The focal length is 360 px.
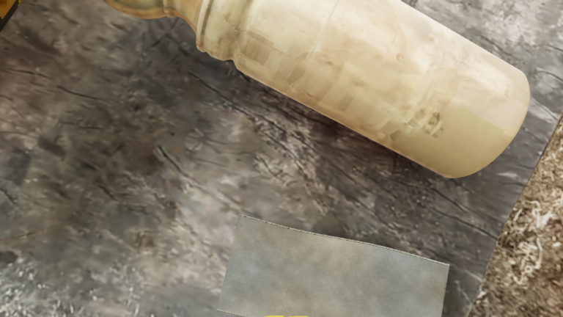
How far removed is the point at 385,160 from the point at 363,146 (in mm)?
20

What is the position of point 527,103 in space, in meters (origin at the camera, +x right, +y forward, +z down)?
(0.135, 0.196, -0.030)

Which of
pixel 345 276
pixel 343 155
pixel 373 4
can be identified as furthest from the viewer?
pixel 343 155

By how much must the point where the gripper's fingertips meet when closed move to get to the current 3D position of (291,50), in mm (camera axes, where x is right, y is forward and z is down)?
(4, 96, -99)

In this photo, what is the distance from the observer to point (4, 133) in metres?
0.271

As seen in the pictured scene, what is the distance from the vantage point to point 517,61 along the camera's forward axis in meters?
0.280

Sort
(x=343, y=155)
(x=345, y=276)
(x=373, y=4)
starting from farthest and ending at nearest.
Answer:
(x=343, y=155) → (x=345, y=276) → (x=373, y=4)

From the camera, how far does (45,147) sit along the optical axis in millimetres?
270

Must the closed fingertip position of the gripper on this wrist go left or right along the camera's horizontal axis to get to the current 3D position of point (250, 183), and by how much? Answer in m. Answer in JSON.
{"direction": "left", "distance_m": 0.024}

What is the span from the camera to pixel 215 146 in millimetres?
271

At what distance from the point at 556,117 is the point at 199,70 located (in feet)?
0.908

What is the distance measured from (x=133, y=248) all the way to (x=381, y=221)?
7.20 inches

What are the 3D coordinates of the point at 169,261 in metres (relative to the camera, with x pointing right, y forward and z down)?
(-0.081, 0.261, 0.075)

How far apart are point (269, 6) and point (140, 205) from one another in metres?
0.172

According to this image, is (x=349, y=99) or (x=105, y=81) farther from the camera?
(x=105, y=81)

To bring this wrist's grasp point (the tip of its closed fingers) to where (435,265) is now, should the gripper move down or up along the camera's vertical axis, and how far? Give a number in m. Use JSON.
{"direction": "down", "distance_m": 0.027}

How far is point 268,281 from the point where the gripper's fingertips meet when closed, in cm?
17.3

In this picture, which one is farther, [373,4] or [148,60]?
[148,60]

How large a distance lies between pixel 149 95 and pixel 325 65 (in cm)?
15.3

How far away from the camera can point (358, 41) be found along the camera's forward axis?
182mm

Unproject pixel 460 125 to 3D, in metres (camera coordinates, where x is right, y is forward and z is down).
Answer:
(0.097, 0.194, -0.018)

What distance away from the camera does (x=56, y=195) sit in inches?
10.47

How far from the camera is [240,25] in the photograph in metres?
0.187

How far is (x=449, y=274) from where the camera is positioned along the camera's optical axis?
260 mm

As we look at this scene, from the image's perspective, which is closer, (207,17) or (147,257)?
(207,17)

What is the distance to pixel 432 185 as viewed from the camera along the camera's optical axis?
268 millimetres

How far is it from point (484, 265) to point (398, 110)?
15.0cm
